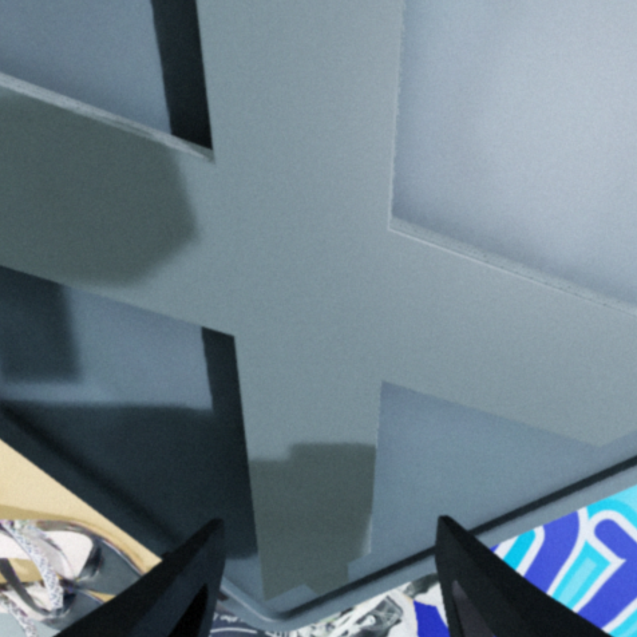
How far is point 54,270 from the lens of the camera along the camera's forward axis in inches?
3.06

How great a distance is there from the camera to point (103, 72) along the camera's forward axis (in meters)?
0.090

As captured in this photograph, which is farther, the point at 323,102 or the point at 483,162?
the point at 483,162

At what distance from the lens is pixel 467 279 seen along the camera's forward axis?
0.074 meters

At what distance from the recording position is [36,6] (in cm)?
8.6

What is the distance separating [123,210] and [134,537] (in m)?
0.131

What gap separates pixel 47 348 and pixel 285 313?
0.086 m

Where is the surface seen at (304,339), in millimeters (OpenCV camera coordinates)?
(-3, 5, 81)

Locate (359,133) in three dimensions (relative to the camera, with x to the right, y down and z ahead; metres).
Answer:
(0.007, -0.032, 0.065)

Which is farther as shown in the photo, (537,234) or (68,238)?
(537,234)

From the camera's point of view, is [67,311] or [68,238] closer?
[68,238]

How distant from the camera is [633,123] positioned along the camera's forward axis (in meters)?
0.088

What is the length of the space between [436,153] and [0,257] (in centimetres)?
9.8

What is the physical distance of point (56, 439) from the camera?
132 millimetres

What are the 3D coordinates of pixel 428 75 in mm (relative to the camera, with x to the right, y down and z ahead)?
(26, -56, 86)

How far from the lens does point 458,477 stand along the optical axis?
132 mm

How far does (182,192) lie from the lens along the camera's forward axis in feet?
0.232

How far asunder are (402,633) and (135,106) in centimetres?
50.2

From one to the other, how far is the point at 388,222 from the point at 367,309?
0.018 meters

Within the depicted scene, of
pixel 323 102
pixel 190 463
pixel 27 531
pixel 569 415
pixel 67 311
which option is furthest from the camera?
pixel 27 531

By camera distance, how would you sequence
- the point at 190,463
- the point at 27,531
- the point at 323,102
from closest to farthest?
the point at 323,102 → the point at 190,463 → the point at 27,531

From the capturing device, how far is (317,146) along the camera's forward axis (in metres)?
0.067
